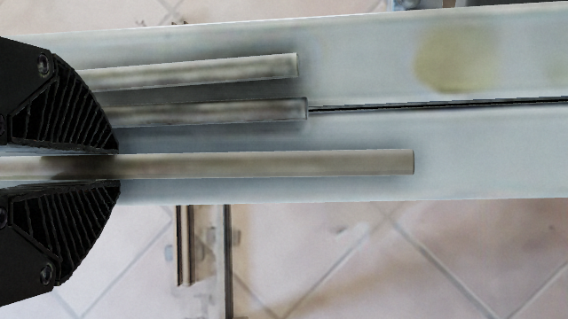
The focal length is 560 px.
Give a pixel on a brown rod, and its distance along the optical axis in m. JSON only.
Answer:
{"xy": [167, 117], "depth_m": 0.199}

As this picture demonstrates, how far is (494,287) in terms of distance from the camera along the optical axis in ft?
3.580

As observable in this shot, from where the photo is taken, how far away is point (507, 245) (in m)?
1.089

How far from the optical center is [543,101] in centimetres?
19.9

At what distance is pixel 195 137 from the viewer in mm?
204

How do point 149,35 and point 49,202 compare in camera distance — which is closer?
point 49,202

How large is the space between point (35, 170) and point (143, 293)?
41.56 inches

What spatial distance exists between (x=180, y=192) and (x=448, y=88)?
0.334 ft

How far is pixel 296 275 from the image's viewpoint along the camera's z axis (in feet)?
3.746

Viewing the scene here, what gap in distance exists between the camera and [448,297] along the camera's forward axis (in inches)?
43.40

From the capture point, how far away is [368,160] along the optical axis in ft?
0.568

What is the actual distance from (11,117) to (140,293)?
3.673 ft

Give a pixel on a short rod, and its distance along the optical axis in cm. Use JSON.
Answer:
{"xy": [259, 67], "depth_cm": 19.3}

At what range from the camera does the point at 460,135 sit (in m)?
0.192

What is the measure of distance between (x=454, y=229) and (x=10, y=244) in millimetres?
1056

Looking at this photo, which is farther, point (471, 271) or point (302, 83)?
point (471, 271)

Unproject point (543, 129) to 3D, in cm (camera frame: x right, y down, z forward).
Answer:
(8.7, -1.0, 18.9)

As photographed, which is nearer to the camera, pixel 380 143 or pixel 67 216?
pixel 67 216

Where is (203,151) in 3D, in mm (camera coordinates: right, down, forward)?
(-29, -3, 204)
